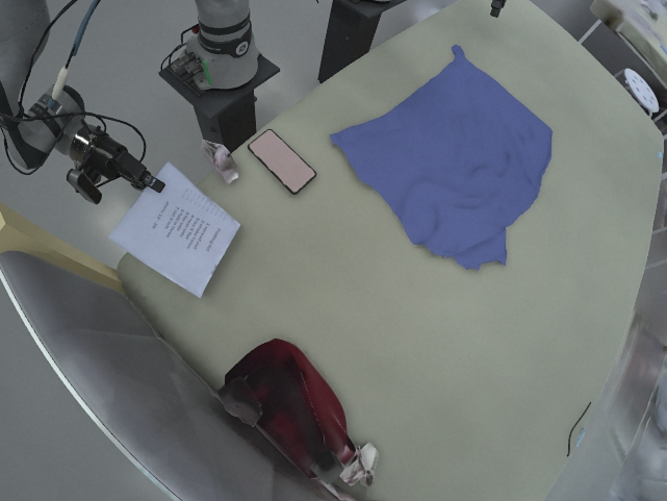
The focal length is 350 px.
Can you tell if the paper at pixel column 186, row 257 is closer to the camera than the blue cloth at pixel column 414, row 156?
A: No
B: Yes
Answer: B
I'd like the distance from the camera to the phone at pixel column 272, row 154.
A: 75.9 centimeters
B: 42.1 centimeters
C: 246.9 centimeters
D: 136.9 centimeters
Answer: A
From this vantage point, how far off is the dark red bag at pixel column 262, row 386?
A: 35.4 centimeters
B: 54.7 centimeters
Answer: B
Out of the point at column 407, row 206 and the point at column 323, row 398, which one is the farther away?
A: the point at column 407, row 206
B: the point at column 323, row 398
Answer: A
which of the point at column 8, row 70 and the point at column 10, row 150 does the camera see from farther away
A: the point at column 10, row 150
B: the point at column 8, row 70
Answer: A
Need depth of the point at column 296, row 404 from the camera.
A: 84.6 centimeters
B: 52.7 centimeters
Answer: B
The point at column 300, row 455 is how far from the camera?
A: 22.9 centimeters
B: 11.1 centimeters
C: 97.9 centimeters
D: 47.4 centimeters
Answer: D
